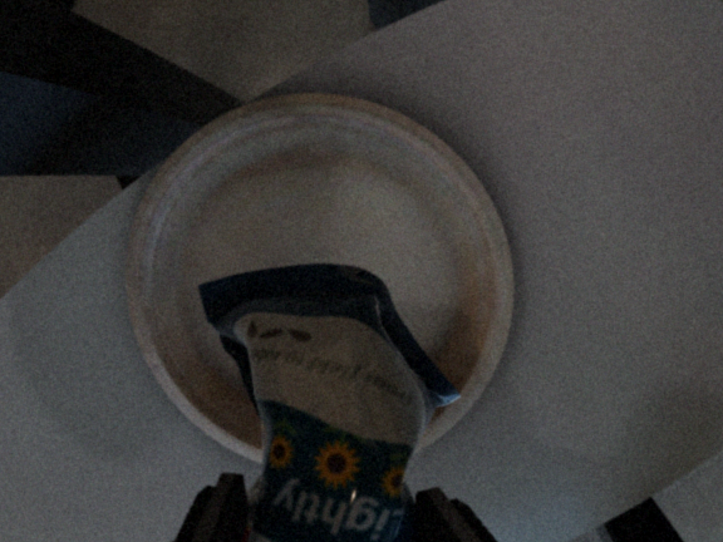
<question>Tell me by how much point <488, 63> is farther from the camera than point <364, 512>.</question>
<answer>4.6 in</answer>
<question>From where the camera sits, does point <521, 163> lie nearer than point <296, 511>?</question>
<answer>no</answer>
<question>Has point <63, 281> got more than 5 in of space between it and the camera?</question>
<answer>yes</answer>
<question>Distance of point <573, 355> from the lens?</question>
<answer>9.7 in</answer>
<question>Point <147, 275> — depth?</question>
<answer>9.3 in</answer>
